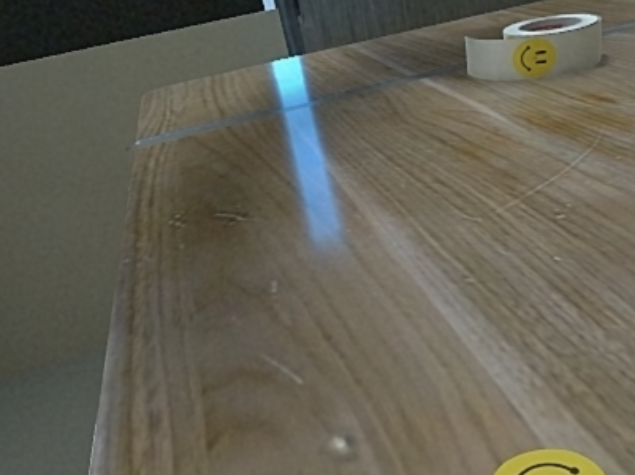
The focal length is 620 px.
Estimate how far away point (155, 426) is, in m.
0.175
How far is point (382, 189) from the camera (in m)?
0.300
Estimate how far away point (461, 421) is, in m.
0.157
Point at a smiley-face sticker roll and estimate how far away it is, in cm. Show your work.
Position in the image: (534, 38)
Endpoints: (467, 58), (601, 39)
Span in pixels = sqrt((601 - 467)^2 + (58 - 39)^2) = 135 px
Physical span ≈ 9.3 cm
Depth = focal length * physical span / span in pixels = 620 * 9.3 / 135 = 42.7 cm
